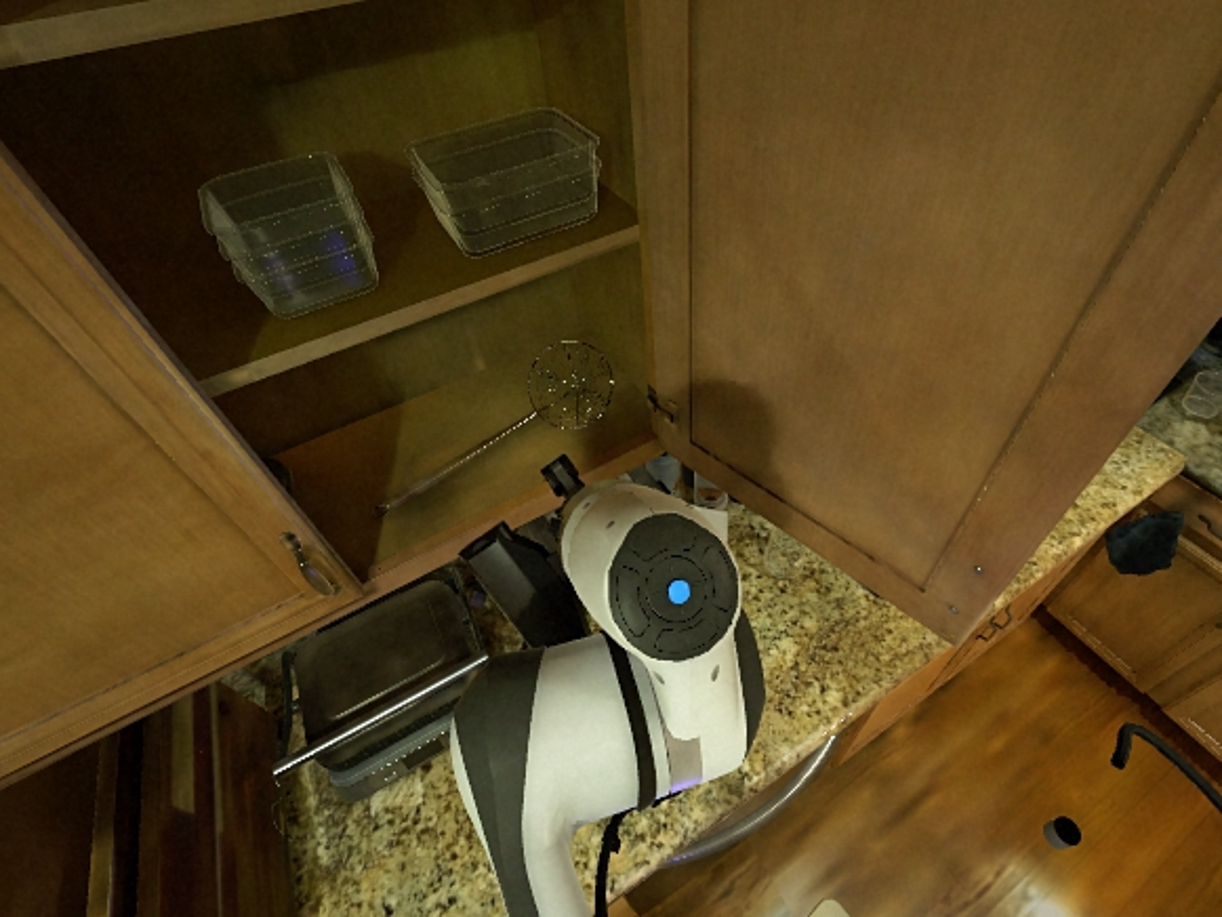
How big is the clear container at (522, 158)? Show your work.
Physical size ≈ 17.6 cm
Opposite edges: (431, 204), (597, 148)
Size in pixels = √((597 - 431)² + (204 - 148)²) = 175 px
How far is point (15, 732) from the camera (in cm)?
59.1
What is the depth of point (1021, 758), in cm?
179.0
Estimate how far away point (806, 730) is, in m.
1.055
